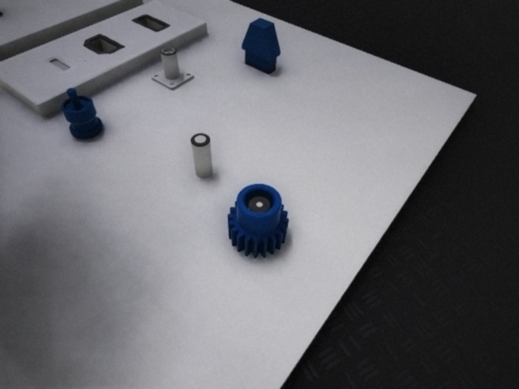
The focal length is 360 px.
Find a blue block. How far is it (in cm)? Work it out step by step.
Location: (256, 53)
Edges: (255, 67), (270, 22)
Size in the image = sqrt((270 - 255)^2 + (67 - 22)^2) = 47 px
Real size ≈ 2.7 cm
Distance from the camera = focal length * real size / size in the image = 360 * 2.7 / 47 = 20.7 cm
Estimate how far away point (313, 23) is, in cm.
26.7
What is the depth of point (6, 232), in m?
0.134
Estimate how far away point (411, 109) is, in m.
0.193
